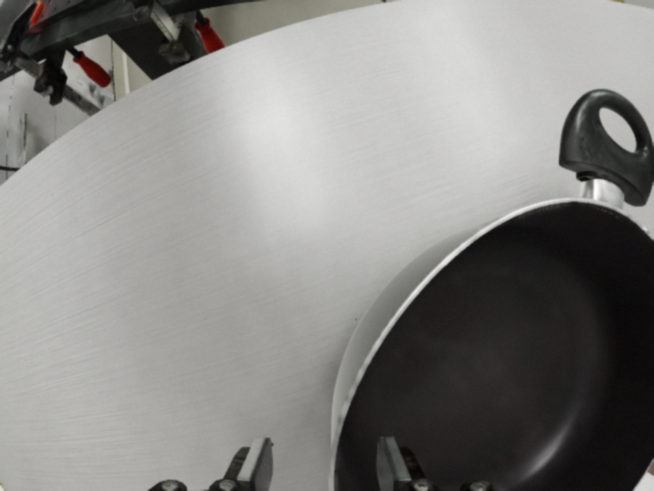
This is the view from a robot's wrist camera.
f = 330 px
For the surface at (4, 98) and the surface at (510, 13), which is farther from the camera? Answer: The surface at (4, 98).
I want to know how far the surface at (4, 98) is from the surface at (68, 36). (Unit: centimeters) Answer: 58.7 cm.
If I'm looking through this camera, how far away is the surface at (132, 274)? (Unit: centimeters) Answer: 22.7 cm.
